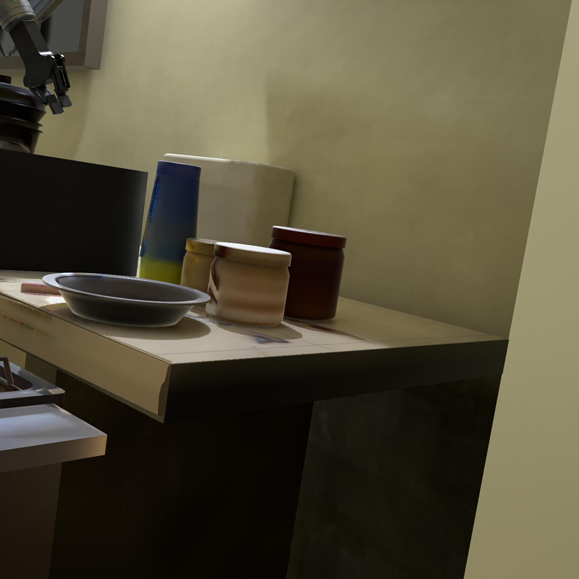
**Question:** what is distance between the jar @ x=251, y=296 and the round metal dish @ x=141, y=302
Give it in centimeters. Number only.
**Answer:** 18.9

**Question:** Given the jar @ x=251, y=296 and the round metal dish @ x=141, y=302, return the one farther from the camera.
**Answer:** jar

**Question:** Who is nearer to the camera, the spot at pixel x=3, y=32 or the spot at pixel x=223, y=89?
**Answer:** spot at pixel x=223, y=89

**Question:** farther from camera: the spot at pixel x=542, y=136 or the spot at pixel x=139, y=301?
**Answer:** spot at pixel x=542, y=136

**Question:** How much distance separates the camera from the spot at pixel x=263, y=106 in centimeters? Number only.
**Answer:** 163.8

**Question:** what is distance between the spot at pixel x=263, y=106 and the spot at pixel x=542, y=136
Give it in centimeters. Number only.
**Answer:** 66.3

